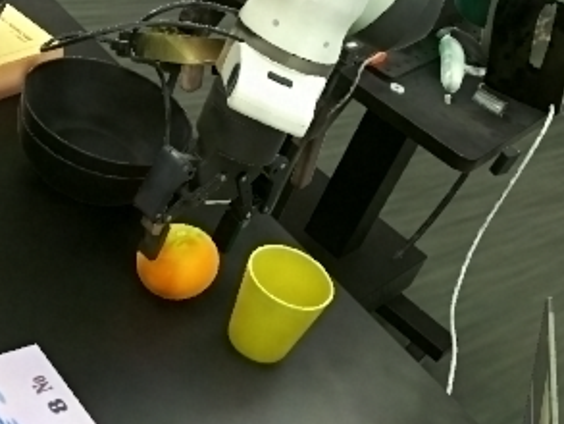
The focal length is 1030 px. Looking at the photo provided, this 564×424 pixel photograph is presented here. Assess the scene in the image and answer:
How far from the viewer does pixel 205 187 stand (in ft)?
2.841

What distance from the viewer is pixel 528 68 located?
134.6cm

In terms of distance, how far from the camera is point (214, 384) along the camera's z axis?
0.861 m

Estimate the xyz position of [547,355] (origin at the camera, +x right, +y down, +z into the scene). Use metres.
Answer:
(0.187, 0.102, 0.740)

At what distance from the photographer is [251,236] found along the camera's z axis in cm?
104.1

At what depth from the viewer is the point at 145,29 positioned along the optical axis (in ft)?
9.286

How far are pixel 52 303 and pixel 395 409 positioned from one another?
32.0 centimetres

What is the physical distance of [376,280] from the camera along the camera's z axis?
79.40 inches

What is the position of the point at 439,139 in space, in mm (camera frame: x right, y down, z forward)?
(183, -83, 1223)

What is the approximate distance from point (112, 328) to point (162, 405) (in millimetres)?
87

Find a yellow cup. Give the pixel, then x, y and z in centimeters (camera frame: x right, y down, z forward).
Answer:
(287, 280), at (0.5, 6.1, 92.0)

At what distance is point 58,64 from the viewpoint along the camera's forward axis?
3.297 ft

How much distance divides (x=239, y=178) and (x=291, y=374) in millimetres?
180

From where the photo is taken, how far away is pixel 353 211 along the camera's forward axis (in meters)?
1.967
